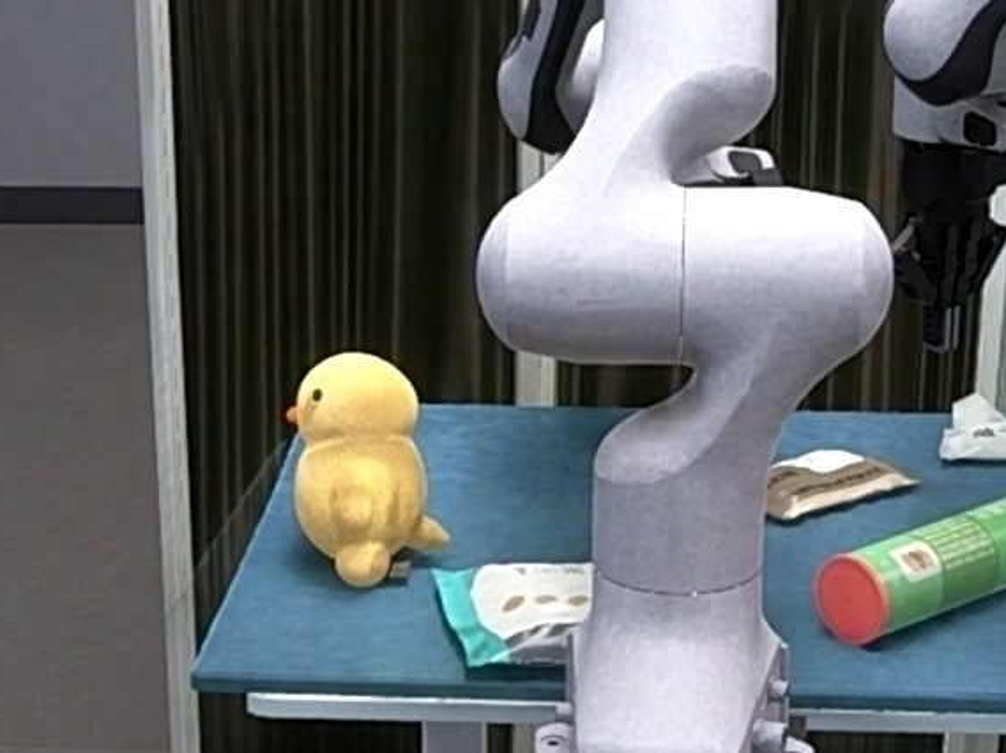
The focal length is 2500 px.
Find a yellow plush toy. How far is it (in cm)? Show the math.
Position in the image: (358, 402)
Edge pixels: (333, 357), (385, 574)
Span in pixels = sqrt((385 - 333)**2 + (574 - 357)**2) = 223 px
True span ~ 17.6 cm
Distance from the camera = focal length * true span / span in pixels = 2500 * 17.6 / 223 = 197.3 cm
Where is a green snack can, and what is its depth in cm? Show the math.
Position in the image: (992, 541)
Edge pixels: (945, 519), (976, 599)
Span in pixels = sqrt((976 - 945)**2 + (599 - 519)**2) = 86 px
True span ~ 6.5 cm
Distance from the camera = focal length * true span / span in pixels = 2500 * 6.5 / 86 = 189.0 cm
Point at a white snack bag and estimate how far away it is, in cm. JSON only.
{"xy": [989, 442], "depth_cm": 220.3}
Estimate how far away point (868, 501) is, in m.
2.13
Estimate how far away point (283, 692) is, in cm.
182.2
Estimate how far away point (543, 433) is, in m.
2.30
